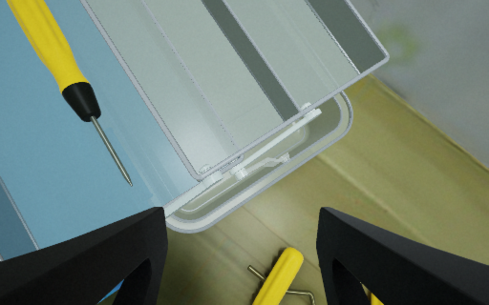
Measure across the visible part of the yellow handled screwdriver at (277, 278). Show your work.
Physical size ≈ 1.7 cm
Edge pixels: (269, 274), (289, 285)
Size in the image = sqrt((289 - 269)^2 + (285 - 274)^2) = 23 px
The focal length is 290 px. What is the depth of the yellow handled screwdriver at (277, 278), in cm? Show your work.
Distance = focal length * physical size / size in the image = 290 * 1.7 / 23 = 21.4 cm
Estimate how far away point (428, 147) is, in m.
0.30
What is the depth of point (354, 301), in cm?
6.4
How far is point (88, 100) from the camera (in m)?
0.16
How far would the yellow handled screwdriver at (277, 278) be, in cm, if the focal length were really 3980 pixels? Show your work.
Distance = focal length * physical size / size in the image = 3980 * 1.7 / 23 = 294.2 cm
